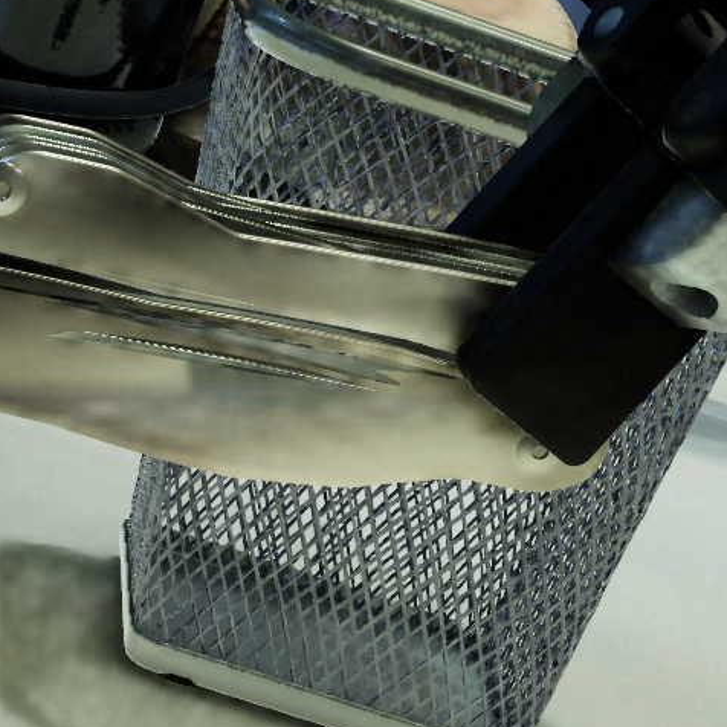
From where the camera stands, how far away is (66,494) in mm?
691

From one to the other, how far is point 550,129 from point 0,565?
193 mm

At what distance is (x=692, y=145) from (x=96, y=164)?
2.82 inches

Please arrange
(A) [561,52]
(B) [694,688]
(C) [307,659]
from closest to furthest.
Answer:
(C) [307,659] < (A) [561,52] < (B) [694,688]

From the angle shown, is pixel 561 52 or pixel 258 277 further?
pixel 561 52

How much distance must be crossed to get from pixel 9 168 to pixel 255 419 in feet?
0.15

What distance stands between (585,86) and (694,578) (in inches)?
13.60

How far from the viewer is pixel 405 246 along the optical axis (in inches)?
18.14

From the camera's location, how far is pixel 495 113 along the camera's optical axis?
56.8 centimetres

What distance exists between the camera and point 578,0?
220.6cm

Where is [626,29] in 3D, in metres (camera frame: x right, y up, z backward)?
(0.033, 0.042, -0.469)

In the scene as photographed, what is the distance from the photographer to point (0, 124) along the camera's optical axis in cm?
44.7

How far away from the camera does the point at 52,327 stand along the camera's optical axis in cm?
44.5

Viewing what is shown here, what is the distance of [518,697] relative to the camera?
1.991 ft

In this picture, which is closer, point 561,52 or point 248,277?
point 248,277

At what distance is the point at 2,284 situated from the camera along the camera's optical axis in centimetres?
44.0

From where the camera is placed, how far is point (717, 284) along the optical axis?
0.45 m

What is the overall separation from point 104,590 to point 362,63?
12.2 cm

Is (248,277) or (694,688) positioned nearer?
(248,277)

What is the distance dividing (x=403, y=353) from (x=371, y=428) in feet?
0.04

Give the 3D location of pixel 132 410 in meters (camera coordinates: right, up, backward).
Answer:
(-0.028, -0.006, -0.451)

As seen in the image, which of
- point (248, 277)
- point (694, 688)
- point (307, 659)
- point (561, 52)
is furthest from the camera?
point (694, 688)

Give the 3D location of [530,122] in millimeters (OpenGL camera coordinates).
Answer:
(22, 32, -484)
